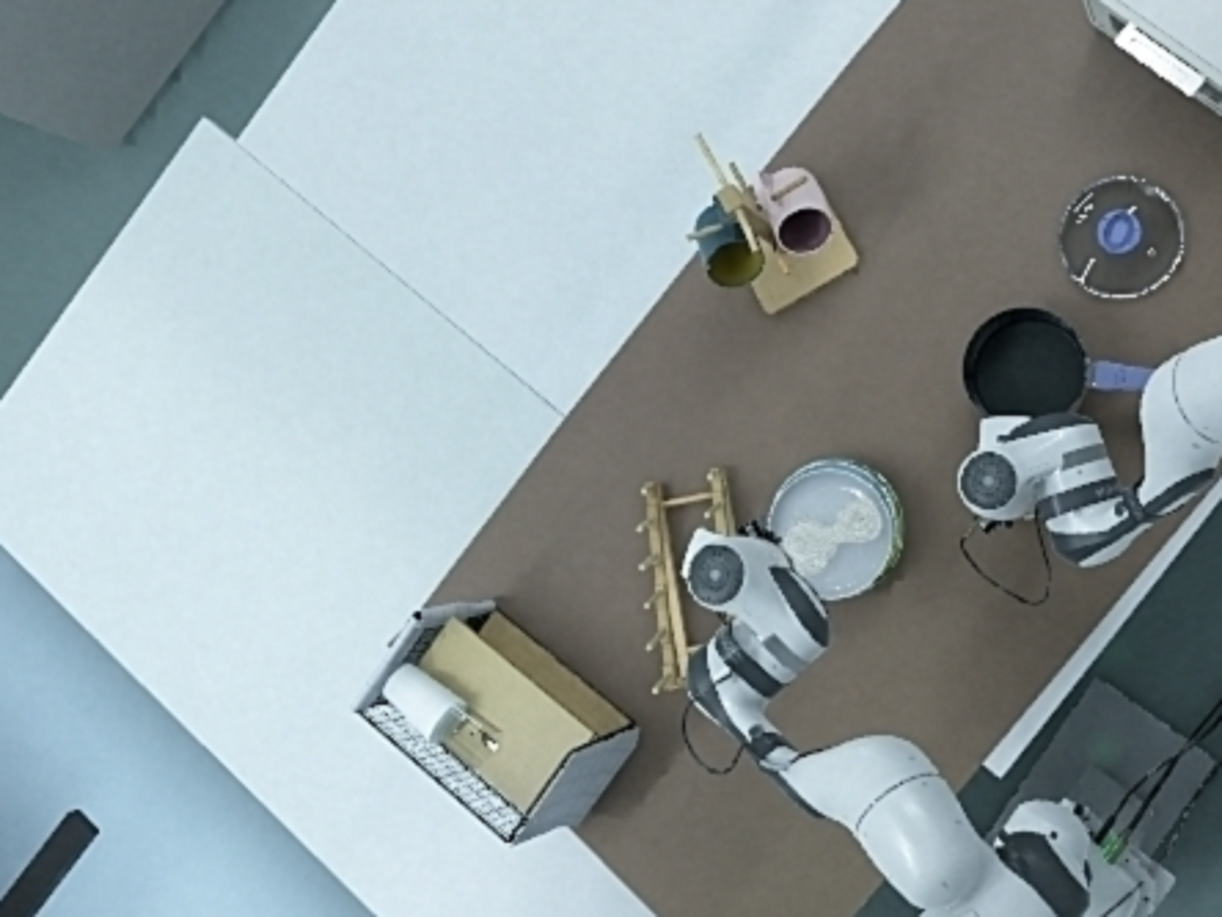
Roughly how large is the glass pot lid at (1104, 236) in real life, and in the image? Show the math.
True size ≈ 17.2 cm
Endpoints: (1057, 236), (1183, 236)
Size in the image = 1183 − 1057 = 126 px
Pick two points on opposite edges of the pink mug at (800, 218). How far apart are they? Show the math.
True size ≈ 12.1 cm
Endpoints: (777, 171), (816, 250)
Size in the image = √((816 − 777)² + (250 − 171)²) = 88 px
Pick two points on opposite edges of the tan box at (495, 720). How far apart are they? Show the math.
True size ≈ 38.3 cm
Endpoints: (398, 639), (594, 802)
Size in the image = √((594 − 398)² + (802 − 639)²) = 255 px
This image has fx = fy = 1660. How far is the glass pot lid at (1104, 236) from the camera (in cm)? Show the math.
Depth = focal length × true size ÷ size in the image = 1660 × 17.2 ÷ 126 = 226.6 cm
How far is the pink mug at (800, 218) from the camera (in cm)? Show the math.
Depth = focal length × true size ÷ size in the image = 1660 × 12.1 ÷ 88 = 228.2 cm
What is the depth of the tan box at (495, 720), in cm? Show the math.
Depth = focal length × true size ÷ size in the image = 1660 × 38.3 ÷ 255 = 249.3 cm
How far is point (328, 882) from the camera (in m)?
3.345
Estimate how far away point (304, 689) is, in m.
2.574
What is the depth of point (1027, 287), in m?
2.344
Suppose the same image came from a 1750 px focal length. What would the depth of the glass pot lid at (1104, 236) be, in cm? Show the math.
Depth = focal length × true size ÷ size in the image = 1750 × 17.2 ÷ 126 = 238.9 cm
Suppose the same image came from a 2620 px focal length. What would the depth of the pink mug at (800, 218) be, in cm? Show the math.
Depth = focal length × true size ÷ size in the image = 2620 × 12.1 ÷ 88 = 360.2 cm
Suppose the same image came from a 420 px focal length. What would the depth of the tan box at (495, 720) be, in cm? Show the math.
Depth = focal length × true size ÷ size in the image = 420 × 38.3 ÷ 255 = 63.1 cm
